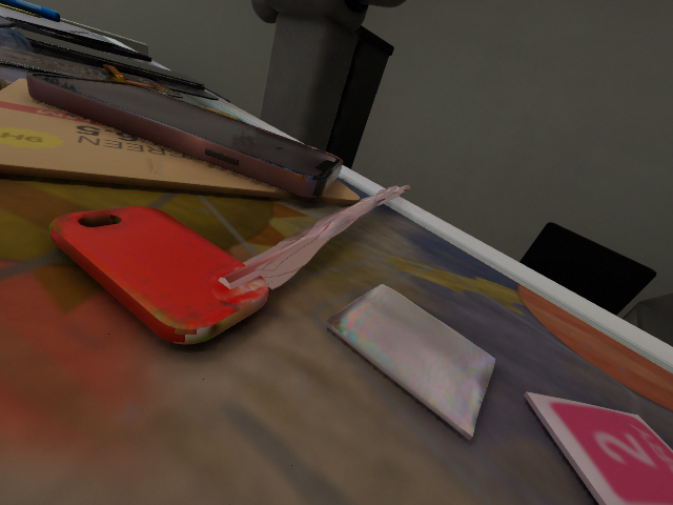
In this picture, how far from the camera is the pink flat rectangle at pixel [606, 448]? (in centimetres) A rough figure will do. Approx. 6 centimeters
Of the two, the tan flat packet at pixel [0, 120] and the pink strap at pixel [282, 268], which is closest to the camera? The pink strap
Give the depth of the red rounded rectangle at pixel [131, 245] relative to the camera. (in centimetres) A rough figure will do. Approx. 7 centimeters
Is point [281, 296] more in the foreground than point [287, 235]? Yes
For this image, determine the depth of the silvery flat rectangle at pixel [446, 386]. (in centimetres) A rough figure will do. Approx. 6 centimeters
